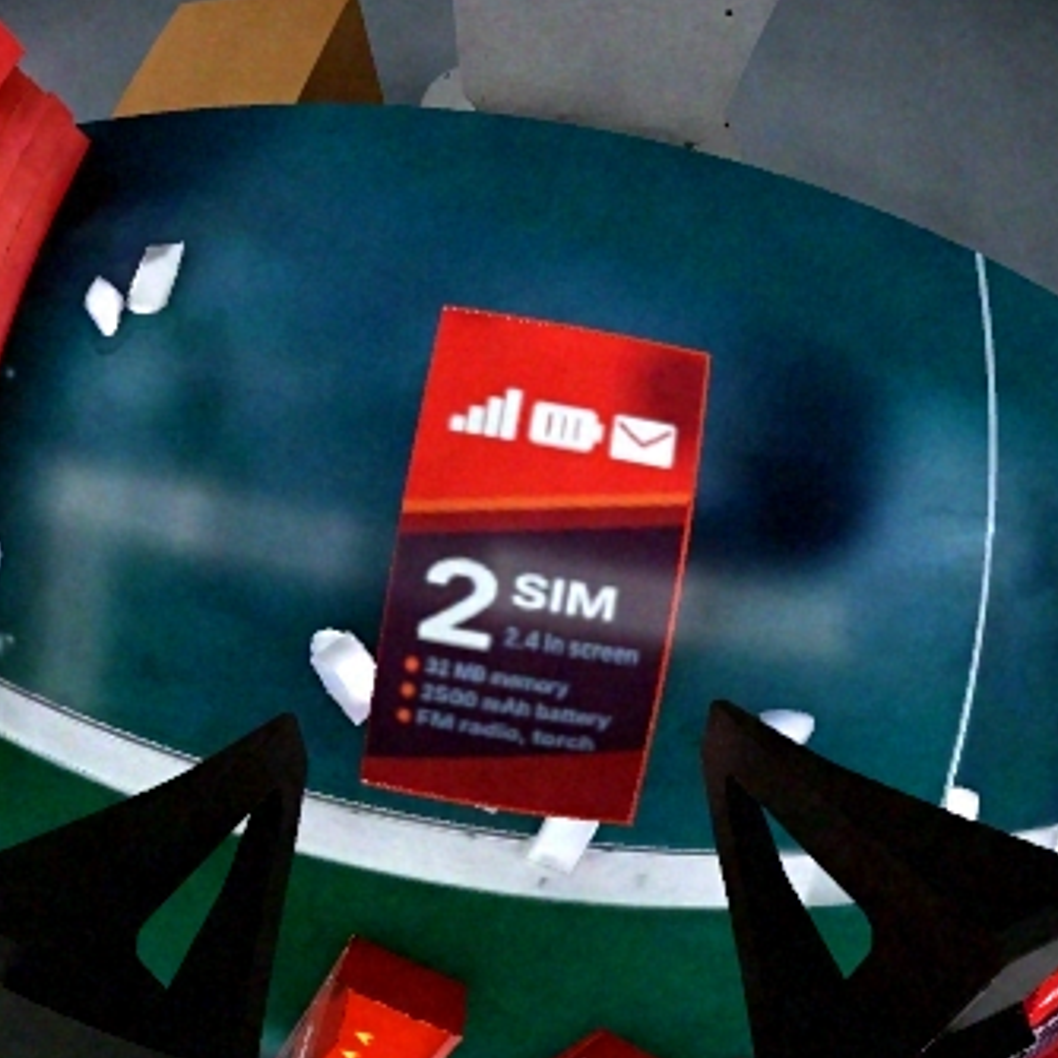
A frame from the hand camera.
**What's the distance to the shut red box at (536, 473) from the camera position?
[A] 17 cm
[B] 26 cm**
[A]

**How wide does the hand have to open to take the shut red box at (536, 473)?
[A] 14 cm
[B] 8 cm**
[B]

